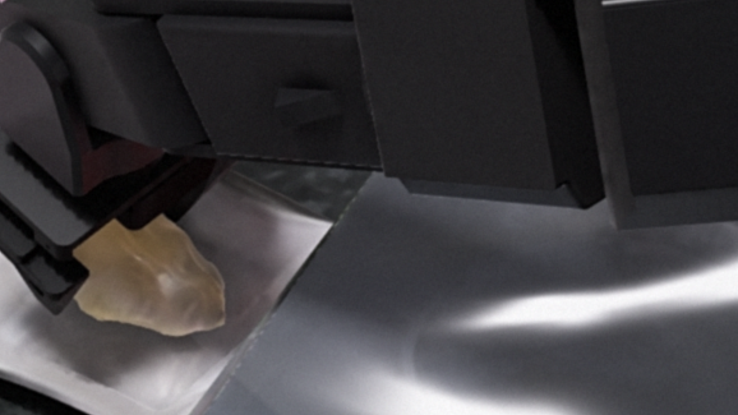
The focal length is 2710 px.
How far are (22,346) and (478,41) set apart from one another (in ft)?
1.35

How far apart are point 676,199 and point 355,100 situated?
0.15 m

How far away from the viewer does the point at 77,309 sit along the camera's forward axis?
49.25 inches

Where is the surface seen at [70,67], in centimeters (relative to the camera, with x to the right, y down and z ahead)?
(-11.7, -5.5, 106.9)

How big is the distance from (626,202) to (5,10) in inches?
12.44

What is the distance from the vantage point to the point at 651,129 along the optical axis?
85.5cm

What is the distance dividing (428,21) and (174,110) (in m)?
0.16

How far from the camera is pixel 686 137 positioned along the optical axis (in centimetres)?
85.4

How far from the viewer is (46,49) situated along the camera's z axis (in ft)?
3.51

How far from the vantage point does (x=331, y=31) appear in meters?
0.95

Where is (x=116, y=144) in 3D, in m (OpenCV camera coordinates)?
(-0.103, -0.026, 1.113)

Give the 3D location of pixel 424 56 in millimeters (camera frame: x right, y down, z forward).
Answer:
(19, -51, 917)

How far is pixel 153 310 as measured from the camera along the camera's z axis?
1217mm

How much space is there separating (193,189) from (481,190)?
313mm

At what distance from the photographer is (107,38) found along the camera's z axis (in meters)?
1.03

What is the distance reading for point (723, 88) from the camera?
0.84 metres

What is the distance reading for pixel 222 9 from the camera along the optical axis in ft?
3.24
